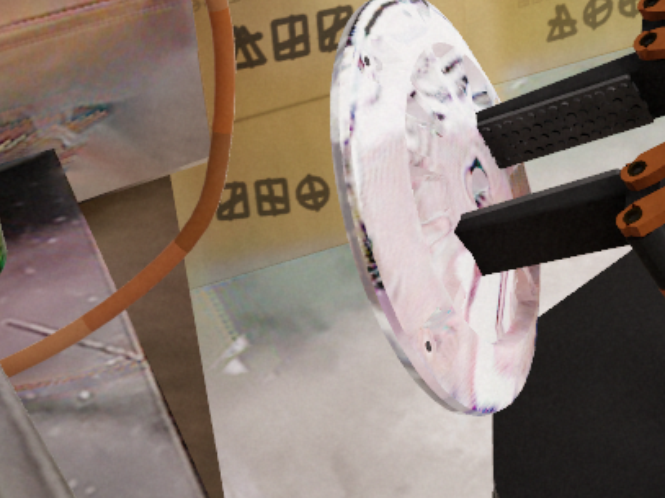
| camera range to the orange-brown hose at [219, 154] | 0.80 m. |
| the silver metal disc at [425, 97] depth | 0.52 m. |
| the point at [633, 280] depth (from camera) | 1.29 m. |
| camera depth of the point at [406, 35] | 0.52 m. |
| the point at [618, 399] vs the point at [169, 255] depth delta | 0.38 m. |
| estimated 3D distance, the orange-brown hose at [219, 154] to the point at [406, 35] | 0.30 m. |
